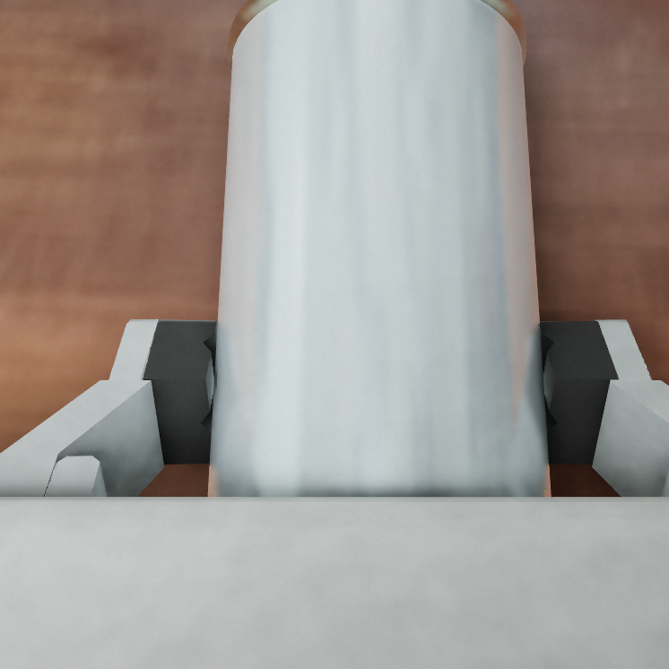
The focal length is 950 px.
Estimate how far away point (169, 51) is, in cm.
21.4
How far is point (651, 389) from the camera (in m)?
0.138
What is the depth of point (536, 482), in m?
0.132
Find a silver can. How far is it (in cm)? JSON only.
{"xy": [402, 212], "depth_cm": 13.3}
